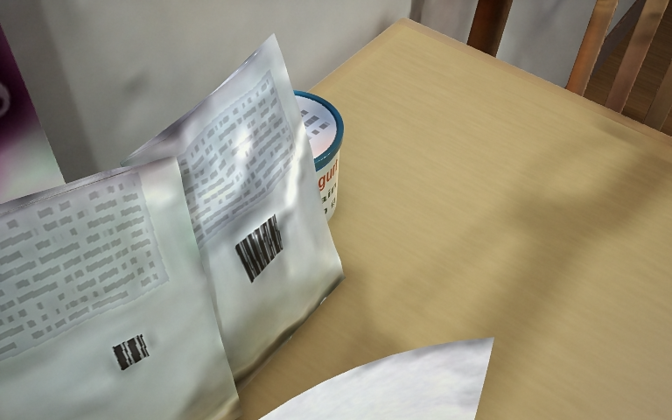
Find the depth of point (417, 350). I need it in millimetres.
157 millimeters
Find the real distance, not the image one, between point (139, 416) and point (63, 114). I need it in millimetres.
192 millimeters
Work out how far point (409, 339) is from point (574, 87). I need it in millimetres.
432 millimeters
closest to cam between point (59, 269) and point (63, 114)?
point (59, 269)
Work out how far point (139, 416) is from the camera's viewpoint. I need it in millimetres.
370 millimeters
